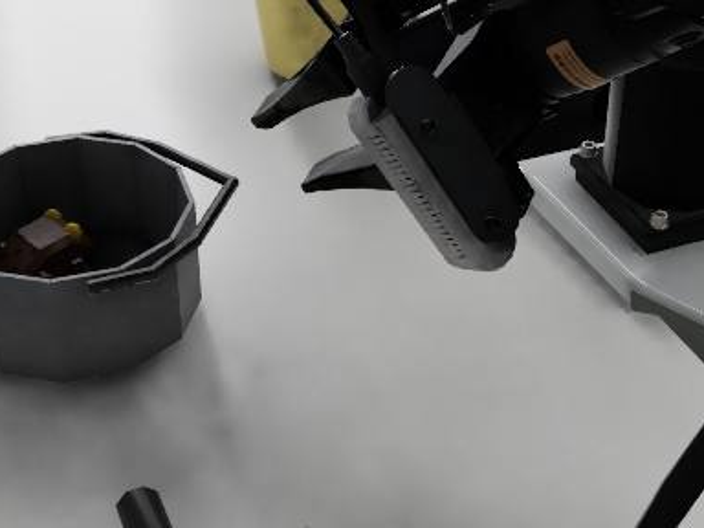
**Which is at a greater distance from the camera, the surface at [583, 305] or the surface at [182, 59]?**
the surface at [182, 59]

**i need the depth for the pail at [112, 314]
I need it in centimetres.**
roughly 73.9 cm

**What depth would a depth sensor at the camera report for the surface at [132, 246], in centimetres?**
roughly 83.6 cm

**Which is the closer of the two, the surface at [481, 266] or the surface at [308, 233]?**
the surface at [481, 266]

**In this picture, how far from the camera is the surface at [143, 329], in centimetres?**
roughly 75.6 cm

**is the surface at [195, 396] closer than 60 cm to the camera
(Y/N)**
N

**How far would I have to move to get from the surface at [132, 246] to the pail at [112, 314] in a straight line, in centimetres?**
roughly 10.2 cm

